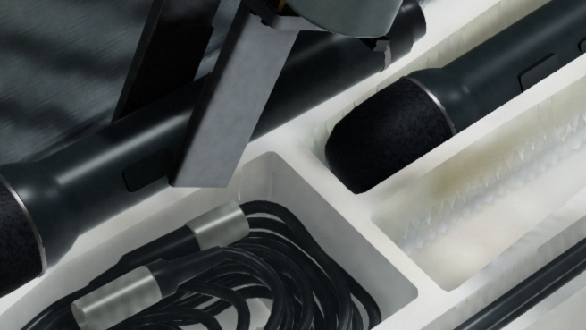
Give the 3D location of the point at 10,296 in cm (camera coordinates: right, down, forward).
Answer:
(-12.6, 5.9, 161.0)

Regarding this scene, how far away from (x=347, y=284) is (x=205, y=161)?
0.19m

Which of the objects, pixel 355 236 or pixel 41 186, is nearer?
pixel 41 186

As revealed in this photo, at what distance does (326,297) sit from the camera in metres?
1.64

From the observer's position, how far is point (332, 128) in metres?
1.67

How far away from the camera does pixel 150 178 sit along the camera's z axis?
4.839 ft

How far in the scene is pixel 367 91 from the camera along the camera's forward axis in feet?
5.50

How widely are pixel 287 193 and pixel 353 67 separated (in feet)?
0.54

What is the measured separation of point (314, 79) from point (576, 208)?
0.614ft

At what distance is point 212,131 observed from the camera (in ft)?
4.82

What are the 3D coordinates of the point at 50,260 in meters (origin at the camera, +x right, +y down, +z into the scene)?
(-0.098, 0.039, 1.460)

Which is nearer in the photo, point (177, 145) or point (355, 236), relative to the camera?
point (177, 145)

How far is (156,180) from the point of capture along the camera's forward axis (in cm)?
147.6

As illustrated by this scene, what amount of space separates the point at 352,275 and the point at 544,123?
0.389 feet

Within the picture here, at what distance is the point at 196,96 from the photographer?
1.49m

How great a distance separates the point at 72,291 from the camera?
163.8cm
